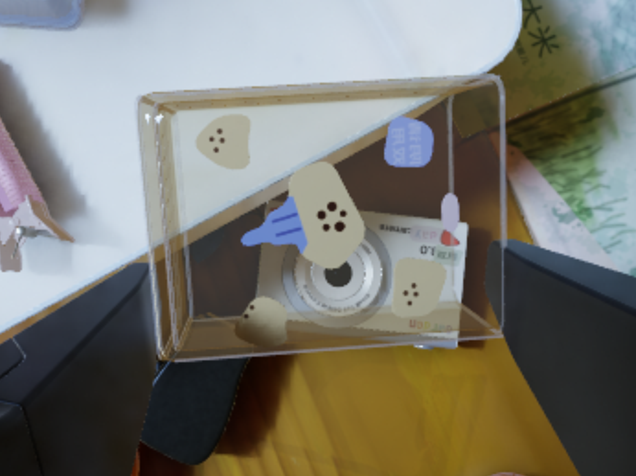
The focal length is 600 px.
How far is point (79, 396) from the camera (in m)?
0.07
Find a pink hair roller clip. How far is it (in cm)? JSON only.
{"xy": [26, 214], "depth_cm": 25.7}
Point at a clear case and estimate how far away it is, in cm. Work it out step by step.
Position in the image: (245, 177)
Edge pixels: (145, 228), (506, 208)
Size in the image = √((506 - 145)² + (228 - 208)²) = 362 px
Physical size ≈ 6.1 cm
Distance from the camera = focal length × physical size / size in the image = 600 × 6.1 / 362 = 10.1 cm
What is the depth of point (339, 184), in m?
0.10
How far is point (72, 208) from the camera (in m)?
0.28
